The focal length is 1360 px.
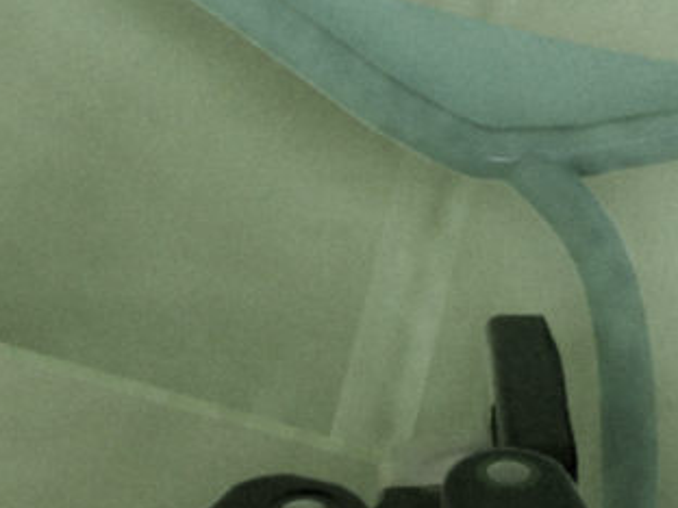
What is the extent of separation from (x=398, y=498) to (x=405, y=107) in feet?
0.205

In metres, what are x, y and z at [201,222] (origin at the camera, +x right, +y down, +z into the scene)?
(-0.021, -0.005, 0.214)

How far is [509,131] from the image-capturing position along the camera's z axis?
0.581ft

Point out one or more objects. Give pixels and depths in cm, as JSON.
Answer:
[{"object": "light blue clothes hanger", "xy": [544, 148], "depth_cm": 17.6}]

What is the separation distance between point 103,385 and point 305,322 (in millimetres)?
41

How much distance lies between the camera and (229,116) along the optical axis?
21.8cm

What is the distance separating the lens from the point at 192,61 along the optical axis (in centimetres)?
21.8

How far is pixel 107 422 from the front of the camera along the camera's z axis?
0.183m

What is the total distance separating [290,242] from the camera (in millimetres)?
216

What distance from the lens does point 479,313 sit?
22.1cm

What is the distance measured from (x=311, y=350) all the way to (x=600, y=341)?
0.185ft

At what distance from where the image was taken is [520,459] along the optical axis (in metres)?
0.125

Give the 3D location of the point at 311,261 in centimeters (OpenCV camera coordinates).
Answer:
(-0.4, 0.1, 21.6)

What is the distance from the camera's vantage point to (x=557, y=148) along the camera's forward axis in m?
0.176
